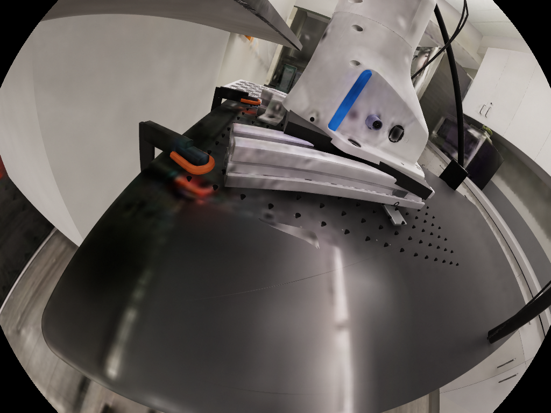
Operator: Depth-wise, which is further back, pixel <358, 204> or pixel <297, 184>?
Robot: Checking pixel <358, 204> against pixel <297, 184>, the farther from the camera turns out to be pixel <358, 204>.
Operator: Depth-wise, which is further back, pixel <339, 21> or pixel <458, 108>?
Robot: Checking pixel <339, 21> against pixel <458, 108>, the farther from the camera turns out to be pixel <458, 108>.
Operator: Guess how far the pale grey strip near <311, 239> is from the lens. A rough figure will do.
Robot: The distance from the camera to the pale grey strip near <311, 239> is 7 in.
